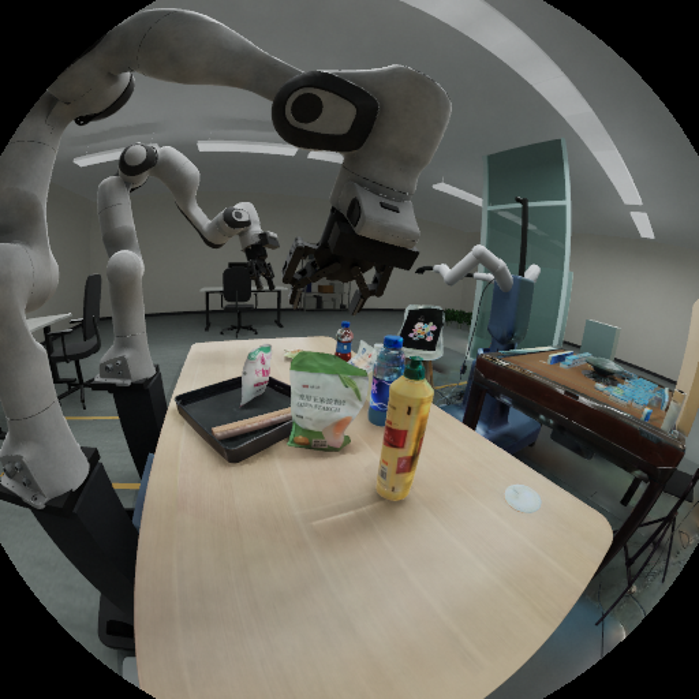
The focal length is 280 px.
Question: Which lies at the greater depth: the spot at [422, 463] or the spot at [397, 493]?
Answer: The spot at [422, 463].

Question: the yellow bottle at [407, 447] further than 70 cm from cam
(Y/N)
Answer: N.

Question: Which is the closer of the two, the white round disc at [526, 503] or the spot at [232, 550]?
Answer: The spot at [232, 550].

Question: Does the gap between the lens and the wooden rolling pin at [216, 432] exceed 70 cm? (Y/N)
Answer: N.

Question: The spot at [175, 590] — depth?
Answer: 18.4 cm.

